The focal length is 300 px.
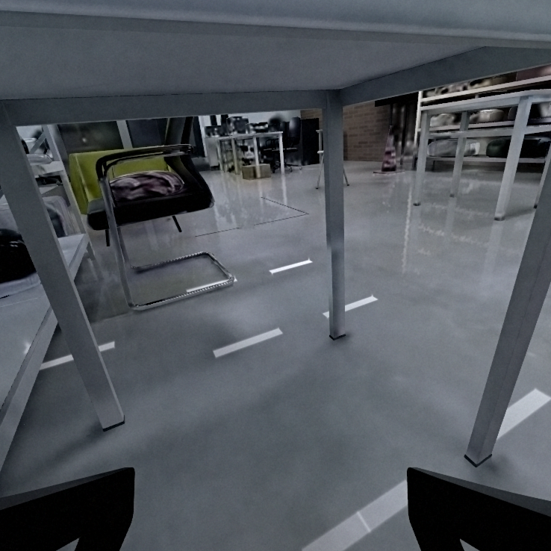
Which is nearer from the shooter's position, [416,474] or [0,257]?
[416,474]

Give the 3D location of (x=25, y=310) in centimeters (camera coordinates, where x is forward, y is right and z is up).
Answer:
(103.6, -86.6, -11.5)

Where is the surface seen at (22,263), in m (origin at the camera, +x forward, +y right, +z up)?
(1.154, -0.978, 0.050)

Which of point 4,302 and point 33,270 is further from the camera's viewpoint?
point 33,270

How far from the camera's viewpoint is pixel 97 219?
1.165 meters

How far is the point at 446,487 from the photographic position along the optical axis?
0.066 m

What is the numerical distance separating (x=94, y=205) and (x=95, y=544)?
4.881ft

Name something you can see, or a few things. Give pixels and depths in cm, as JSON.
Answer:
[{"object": "crumpled pinkish cloth", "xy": [127, 183], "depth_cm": 124.5}]

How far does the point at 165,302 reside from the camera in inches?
53.96

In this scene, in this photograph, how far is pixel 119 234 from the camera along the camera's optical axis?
166.4 cm

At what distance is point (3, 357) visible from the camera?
31.42 inches

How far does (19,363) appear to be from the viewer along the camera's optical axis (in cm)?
76.5

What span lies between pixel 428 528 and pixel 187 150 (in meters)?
1.347

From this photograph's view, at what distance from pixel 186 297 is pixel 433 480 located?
1.416m

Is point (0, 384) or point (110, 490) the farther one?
point (0, 384)

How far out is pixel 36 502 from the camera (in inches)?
2.06

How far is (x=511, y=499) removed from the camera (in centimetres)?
5.2

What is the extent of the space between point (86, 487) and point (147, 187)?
1.366 meters
